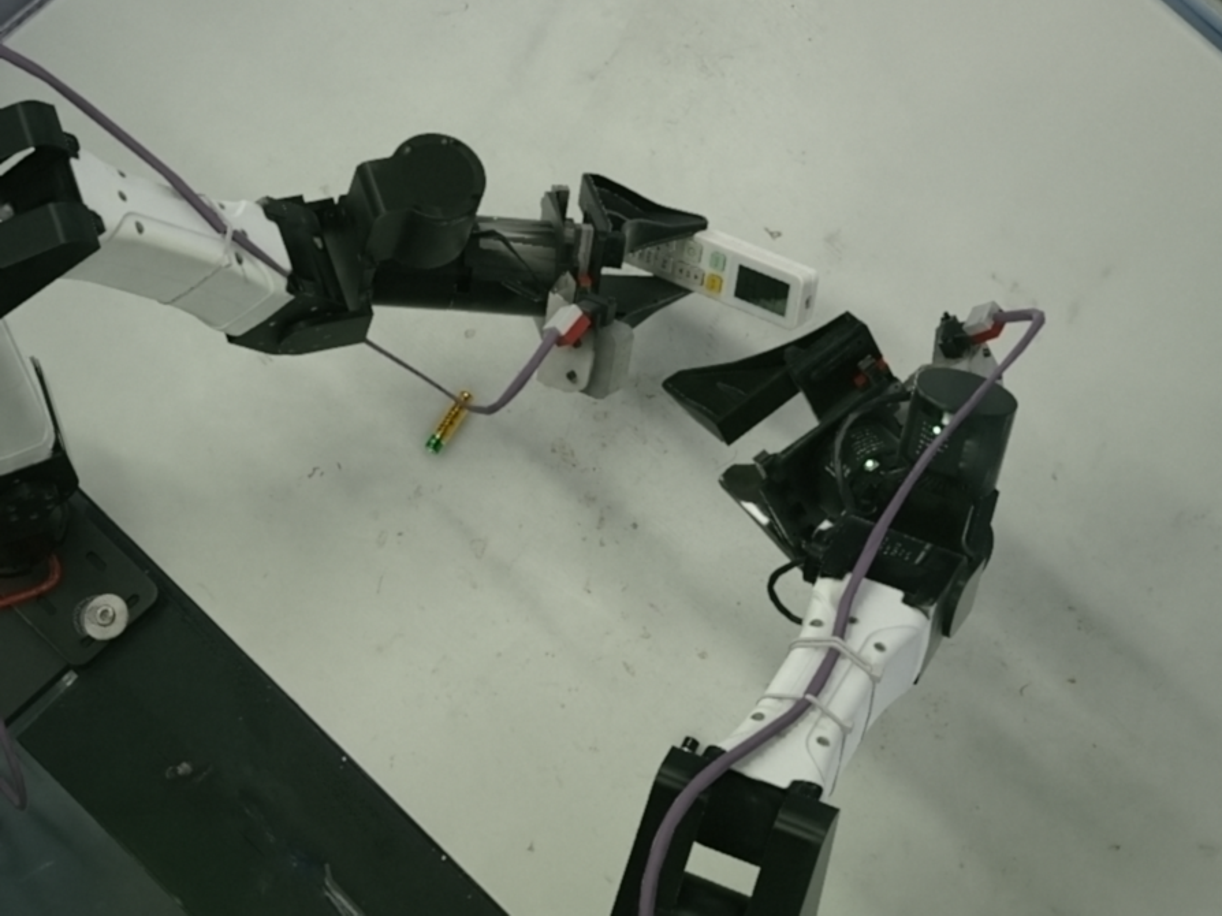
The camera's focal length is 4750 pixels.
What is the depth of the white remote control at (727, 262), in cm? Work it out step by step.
Real size ≈ 3.9 cm
Edges: (713, 299), (738, 238)
Size in the image = √((738 − 713)² + (299 − 238)²) = 66 px
Depth = focal length × real size / size in the image = 4750 × 3.9 / 66 = 280.7 cm
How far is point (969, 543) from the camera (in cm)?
257.8
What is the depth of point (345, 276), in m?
2.744
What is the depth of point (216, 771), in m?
2.845
